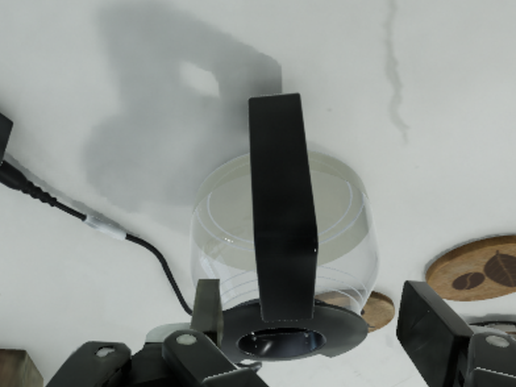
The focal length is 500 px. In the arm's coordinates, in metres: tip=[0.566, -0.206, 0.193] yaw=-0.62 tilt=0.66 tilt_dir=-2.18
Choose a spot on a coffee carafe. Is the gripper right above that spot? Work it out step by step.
Coffee carafe: pixel (266, 254)
Spot straight below the gripper: (283, 54)
Gap right in the picture: about -0.011 m
Gap up in the picture: about -0.017 m
Picture right, in the arm's axes = (cos(yaw), sin(yaw)) = (cos(-0.62), sin(-0.62)) = (0.814, -0.581)
Picture up, in the arm's axes = (-sin(yaw), cos(yaw)) = (0.581, 0.814)
Move = gap right * picture right + gap up * picture up = -0.011 * (0.814, -0.581) + (-0.017) * (0.581, 0.814) = (-0.019, -0.007) m
New position = tip + move = (0.566, -0.206) + (-0.019, -0.007) = (0.547, -0.213) m
Distance to move = sqrt((-0.019)^2 + (-0.007)^2) = 0.02025 m
Lined up (within 0.02 m)? 0.02025 >= 0.02, so no
